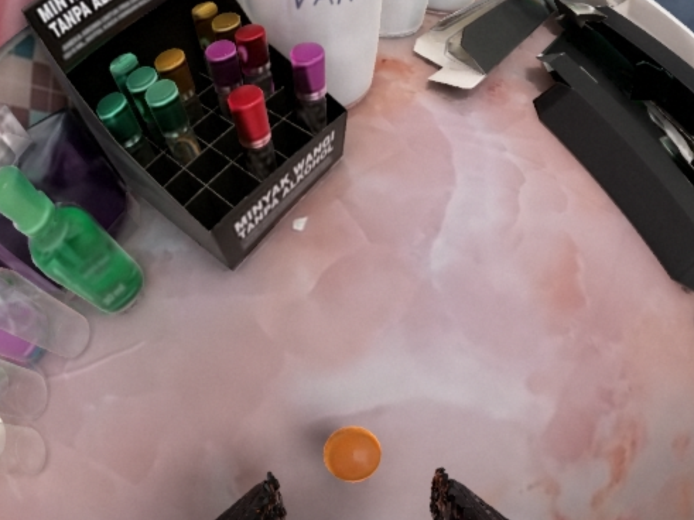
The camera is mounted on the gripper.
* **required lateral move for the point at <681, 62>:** right
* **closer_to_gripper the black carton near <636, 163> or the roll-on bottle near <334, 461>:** roll-on bottle
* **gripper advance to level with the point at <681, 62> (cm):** 20.1
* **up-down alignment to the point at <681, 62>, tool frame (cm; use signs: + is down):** -22.0
